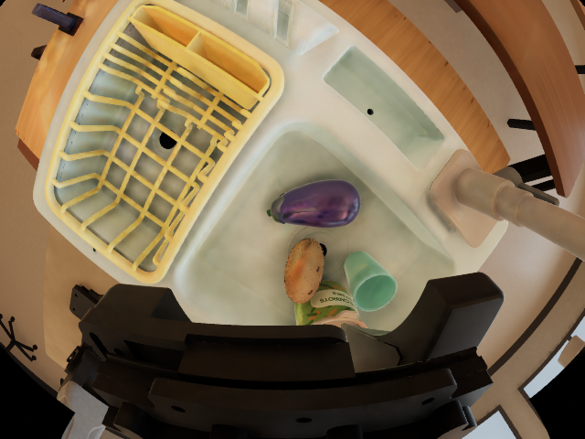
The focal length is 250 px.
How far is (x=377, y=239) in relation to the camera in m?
0.241

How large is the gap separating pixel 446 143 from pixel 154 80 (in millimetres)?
225

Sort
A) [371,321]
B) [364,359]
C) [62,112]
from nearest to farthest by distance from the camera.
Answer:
[364,359]
[62,112]
[371,321]

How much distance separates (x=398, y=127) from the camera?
7.25 inches

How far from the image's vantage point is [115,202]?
189 mm

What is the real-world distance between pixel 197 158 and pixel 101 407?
0.296 m

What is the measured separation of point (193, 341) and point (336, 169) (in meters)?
0.195

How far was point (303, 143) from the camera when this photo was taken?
0.668ft

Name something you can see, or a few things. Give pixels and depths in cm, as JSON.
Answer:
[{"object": "brown cookie", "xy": [297, 272], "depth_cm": 19.5}, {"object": "yellow dish rack", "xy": [228, 59], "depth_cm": 13.4}, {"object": "faucet spout", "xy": [508, 191], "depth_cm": 11.2}, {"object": "teal cup", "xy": [368, 282], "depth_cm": 23.6}, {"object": "purple eggplant", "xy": [310, 200], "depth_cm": 18.6}]

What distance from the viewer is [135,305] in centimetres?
4.6

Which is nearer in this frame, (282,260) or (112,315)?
(112,315)

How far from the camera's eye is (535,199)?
0.093 metres

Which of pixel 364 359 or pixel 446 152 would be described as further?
pixel 446 152

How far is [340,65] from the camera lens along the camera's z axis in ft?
0.539

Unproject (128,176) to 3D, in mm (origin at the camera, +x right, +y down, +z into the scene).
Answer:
(-145, -38, 185)

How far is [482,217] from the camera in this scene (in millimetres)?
170

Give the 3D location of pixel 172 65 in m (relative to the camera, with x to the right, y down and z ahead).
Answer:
(-0.091, -0.117, 0.148)
